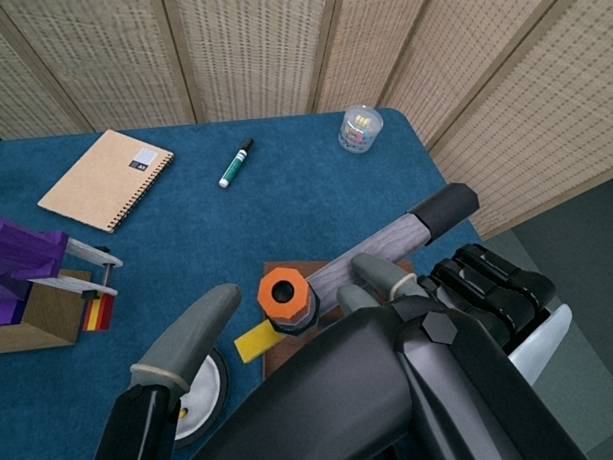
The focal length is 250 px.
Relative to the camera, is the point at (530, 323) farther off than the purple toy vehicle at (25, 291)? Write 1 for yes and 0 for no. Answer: 0
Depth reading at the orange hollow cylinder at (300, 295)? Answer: 0.111 m
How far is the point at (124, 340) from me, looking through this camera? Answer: 0.406 m
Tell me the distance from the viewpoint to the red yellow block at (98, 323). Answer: 0.274 m
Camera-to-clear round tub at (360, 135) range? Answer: 0.605 m
